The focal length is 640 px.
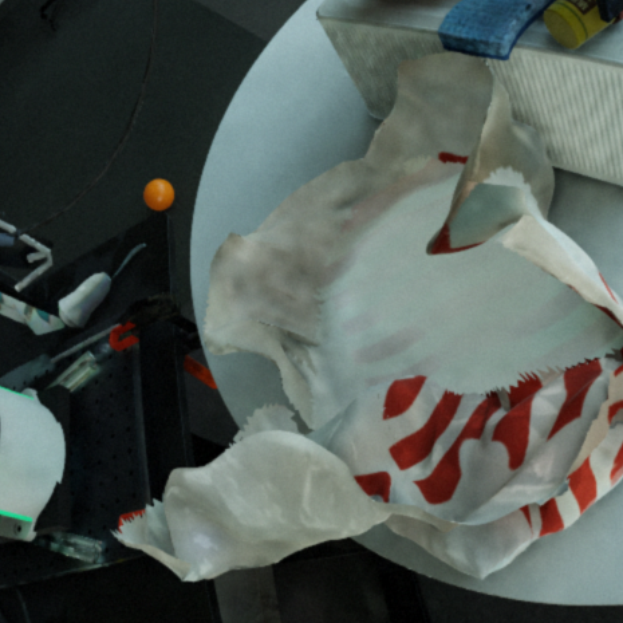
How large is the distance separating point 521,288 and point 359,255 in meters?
0.18

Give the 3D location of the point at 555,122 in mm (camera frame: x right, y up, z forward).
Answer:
(213, 165, 517)

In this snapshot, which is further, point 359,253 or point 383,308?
point 359,253

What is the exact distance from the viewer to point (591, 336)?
49.9cm

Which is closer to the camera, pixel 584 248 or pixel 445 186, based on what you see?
pixel 584 248

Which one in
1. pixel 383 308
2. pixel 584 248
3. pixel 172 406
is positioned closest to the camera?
pixel 584 248

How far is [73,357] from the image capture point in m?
0.79

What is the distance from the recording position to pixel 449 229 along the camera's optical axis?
1.380 feet

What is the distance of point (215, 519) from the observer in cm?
38.6

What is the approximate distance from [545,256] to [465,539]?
0.681 feet

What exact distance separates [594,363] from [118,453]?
50.8 cm

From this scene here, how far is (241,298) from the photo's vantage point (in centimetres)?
59.0

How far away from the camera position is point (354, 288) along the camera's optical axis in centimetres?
64.3

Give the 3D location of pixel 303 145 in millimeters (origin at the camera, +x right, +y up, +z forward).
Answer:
(-12, 203, 771)

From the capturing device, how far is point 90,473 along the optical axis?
697 mm

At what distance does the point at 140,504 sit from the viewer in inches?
25.31

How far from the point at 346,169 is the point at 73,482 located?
47.4 centimetres
